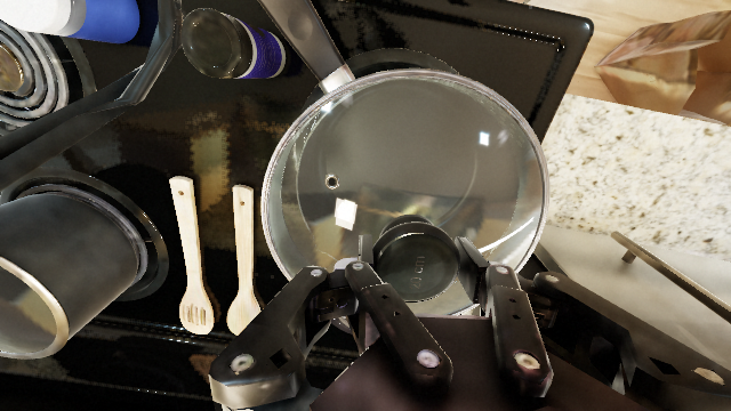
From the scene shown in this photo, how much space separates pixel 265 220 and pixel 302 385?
135 mm

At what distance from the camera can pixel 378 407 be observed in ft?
0.208

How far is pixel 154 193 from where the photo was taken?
0.369 meters

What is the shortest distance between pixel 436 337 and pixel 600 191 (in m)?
0.467

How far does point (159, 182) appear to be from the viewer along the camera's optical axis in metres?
0.361

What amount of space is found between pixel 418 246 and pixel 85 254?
0.413 meters

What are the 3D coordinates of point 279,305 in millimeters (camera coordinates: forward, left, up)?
(94, 30, -35)

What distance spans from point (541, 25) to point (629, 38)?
1.204 meters

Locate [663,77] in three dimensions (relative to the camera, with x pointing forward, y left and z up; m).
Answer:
(0.811, -0.897, 0.387)

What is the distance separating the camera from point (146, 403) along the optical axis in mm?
427

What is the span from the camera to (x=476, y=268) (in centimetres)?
13.1

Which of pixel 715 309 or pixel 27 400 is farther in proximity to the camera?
pixel 27 400

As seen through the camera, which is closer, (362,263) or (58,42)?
(362,263)

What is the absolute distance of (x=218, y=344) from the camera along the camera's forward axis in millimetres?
486

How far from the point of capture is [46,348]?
1.055 feet

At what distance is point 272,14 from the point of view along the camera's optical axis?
0.631 ft

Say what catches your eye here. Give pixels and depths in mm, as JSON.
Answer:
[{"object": "spice bottle", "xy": [270, 63], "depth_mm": 253}, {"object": "dark grey pot", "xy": [37, 234], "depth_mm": 300}, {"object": "wooden utensil", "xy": [239, 311], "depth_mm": 449}]

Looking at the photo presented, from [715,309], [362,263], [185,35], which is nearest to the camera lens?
[362,263]
